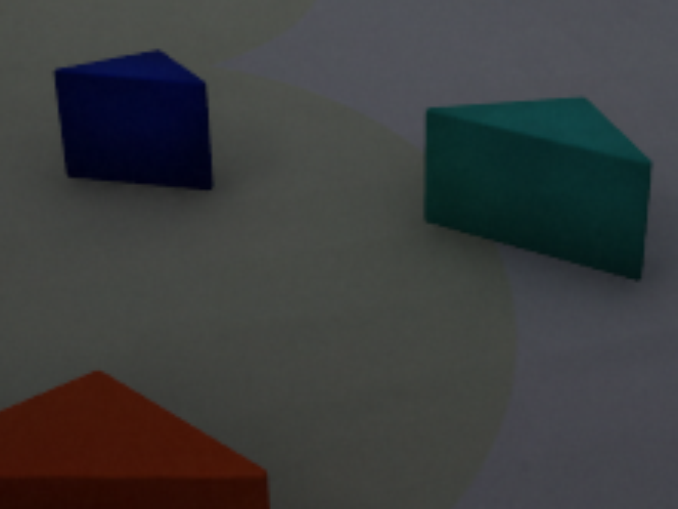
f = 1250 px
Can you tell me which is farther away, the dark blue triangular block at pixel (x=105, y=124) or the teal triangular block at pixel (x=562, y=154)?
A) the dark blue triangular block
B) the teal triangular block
A)
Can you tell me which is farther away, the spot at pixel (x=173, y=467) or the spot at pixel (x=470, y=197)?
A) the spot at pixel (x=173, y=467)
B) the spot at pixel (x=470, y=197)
B)
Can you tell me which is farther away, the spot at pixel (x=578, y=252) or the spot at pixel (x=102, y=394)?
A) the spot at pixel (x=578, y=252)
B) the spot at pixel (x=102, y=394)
A)
